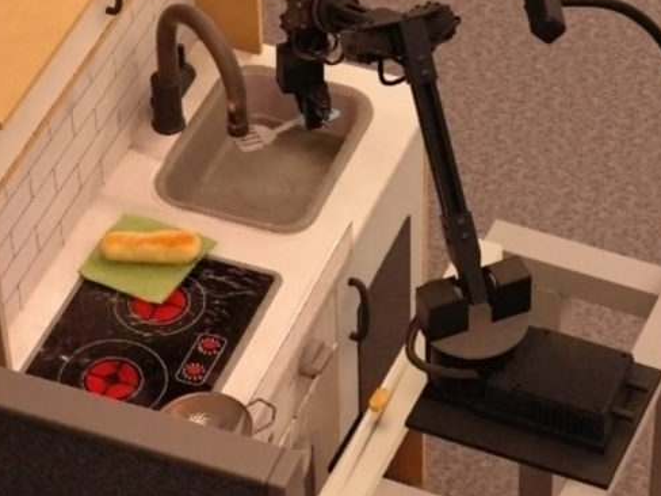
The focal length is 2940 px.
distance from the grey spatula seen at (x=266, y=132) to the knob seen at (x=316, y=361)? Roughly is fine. Around 1 ft.
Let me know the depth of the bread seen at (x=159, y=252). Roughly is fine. About 10 ft from the camera.
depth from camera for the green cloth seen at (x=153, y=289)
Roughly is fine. 10 ft or so.
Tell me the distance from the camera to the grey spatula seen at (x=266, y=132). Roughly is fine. Close to 10 ft.
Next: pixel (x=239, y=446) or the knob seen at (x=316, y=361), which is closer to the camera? It looks like pixel (x=239, y=446) is nearer.
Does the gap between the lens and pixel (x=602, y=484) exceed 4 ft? Yes.
